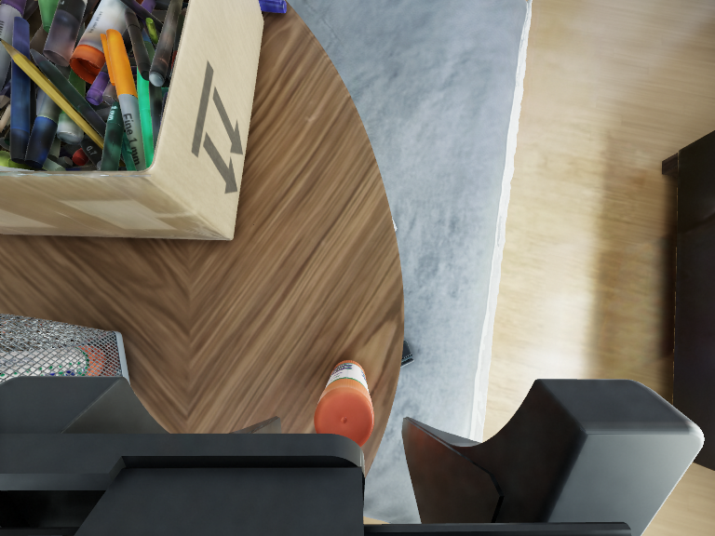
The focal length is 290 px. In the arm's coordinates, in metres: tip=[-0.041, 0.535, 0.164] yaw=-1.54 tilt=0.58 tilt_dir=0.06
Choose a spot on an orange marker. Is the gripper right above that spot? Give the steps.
Orange marker: pixel (128, 97)
Spot straight below the gripper: (345, 393)
Gap right in the image: about -0.164 m
Gap up in the image: about 0.213 m
Image right, in the arm's axes = (cos(yaw), sin(yaw)) = (cos(-1.54), sin(-1.54)) = (0.031, -1.000)
Image up, in the arm's axes = (-sin(yaw), cos(yaw)) = (1.000, 0.031)
Move = gap right * image right + gap up * image up = -0.164 * (0.031, -1.000) + 0.213 * (1.000, 0.031) = (0.208, 0.171) m
New position = tip + move = (-0.041, 0.535) + (0.208, 0.171) = (0.167, 0.706) m
Distance to move = sqrt(0.208^2 + 0.171^2) = 0.269 m
Lined up (within 0.02 m)? 0.269 >= 0.02, so no
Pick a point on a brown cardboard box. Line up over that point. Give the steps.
Brown cardboard box: pixel (34, 205)
Spot straight below the gripper: (345, 393)
Gap right in the image: about -0.194 m
Gap up in the image: about 0.120 m
Image right, in the arm's axes = (cos(yaw), sin(yaw)) = (cos(-1.54), sin(-1.54)) = (0.031, -1.000)
Image up, in the arm's axes = (-sin(yaw), cos(yaw)) = (1.000, 0.031)
Move = gap right * image right + gap up * image up = -0.194 * (0.031, -1.000) + 0.120 * (1.000, 0.031) = (0.114, 0.198) m
New position = tip + move = (-0.041, 0.535) + (0.114, 0.198) = (0.073, 0.733) m
Distance to move = sqrt(0.114^2 + 0.198^2) = 0.228 m
Lined up before the move (within 0.02 m)? 0.228 >= 0.02, so no
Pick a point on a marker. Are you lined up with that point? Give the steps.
Marker: pixel (68, 22)
Spot straight below the gripper: (345, 393)
Gap right in the image: about -0.215 m
Gap up in the image: about 0.272 m
Image right, in the arm's axes = (cos(yaw), sin(yaw)) = (cos(-1.54), sin(-1.54)) = (0.031, -1.000)
Image up, in the arm's axes = (-sin(yaw), cos(yaw)) = (1.000, 0.031)
Move = gap right * image right + gap up * image up = -0.215 * (0.031, -1.000) + 0.272 * (1.000, 0.031) = (0.265, 0.223) m
New position = tip + move = (-0.041, 0.535) + (0.265, 0.223) = (0.224, 0.758) m
Distance to move = sqrt(0.265^2 + 0.223^2) = 0.346 m
Lined up (within 0.02 m)? 0.346 >= 0.02, so no
